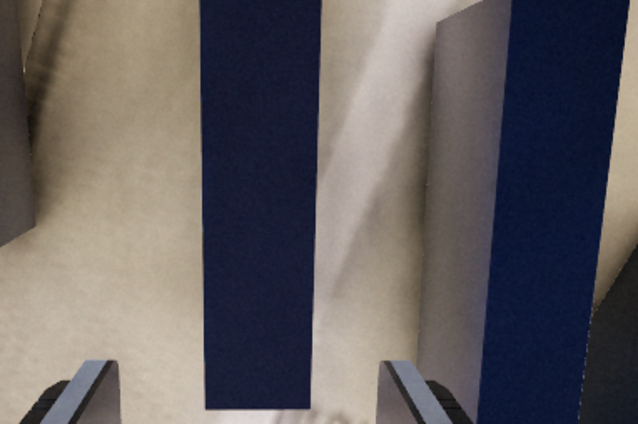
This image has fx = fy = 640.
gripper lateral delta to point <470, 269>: Right: 0.074 m.
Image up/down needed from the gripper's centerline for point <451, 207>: Up.
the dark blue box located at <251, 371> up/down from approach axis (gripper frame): Down: 0.013 m.
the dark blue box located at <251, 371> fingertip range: 0.050 m.
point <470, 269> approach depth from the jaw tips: 0.066 m.
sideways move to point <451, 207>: Right: 0.074 m.
